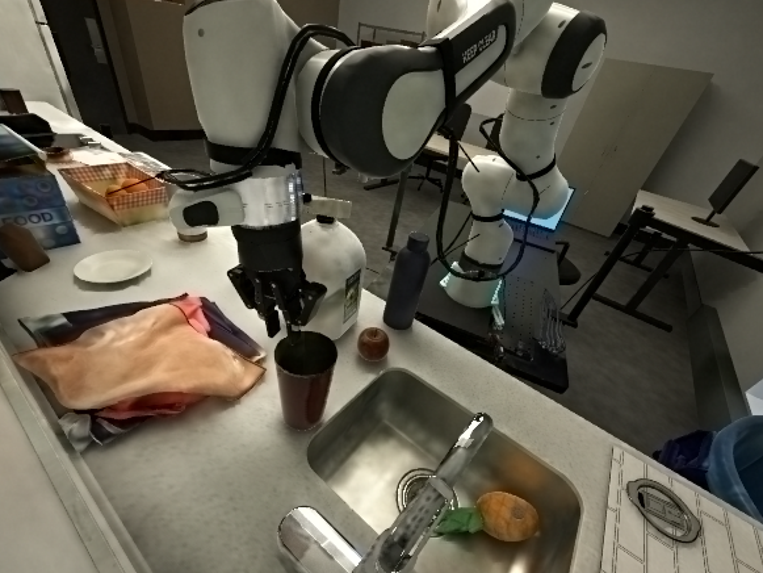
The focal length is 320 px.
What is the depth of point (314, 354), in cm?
50.9
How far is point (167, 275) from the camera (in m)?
0.767
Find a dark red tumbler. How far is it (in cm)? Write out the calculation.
Position in the image: (314, 372)
Endpoints: (305, 331), (305, 429)
Size in the image = 429 - 331 = 98 px
Real size: about 15.4 cm
Distance = focal length * real size / size in the image = 320 * 15.4 / 98 = 50.3 cm
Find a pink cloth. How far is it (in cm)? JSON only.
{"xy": [160, 400], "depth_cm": 48.2}
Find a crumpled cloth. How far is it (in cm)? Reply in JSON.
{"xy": [116, 347], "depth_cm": 47.7}
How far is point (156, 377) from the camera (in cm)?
46.3
